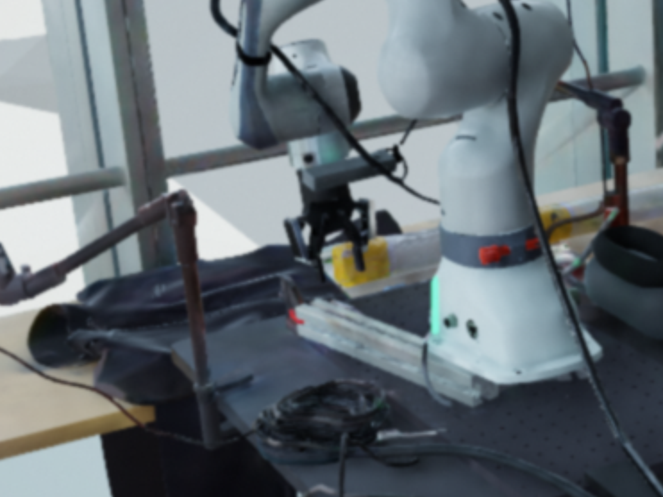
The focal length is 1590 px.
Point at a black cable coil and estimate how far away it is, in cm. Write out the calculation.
Position in the image: (276, 437)
Edge pixels: (257, 443), (387, 404)
Size in pixels = sqrt((387 - 257)^2 + (443 - 404)^2) = 136 px
True size ≈ 15.8 cm
Distance from the camera = focal length * true size / size in pixels = 1590 * 15.8 / 136 = 184.7 cm
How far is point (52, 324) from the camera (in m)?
2.427
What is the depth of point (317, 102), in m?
2.174
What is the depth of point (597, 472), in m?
1.615
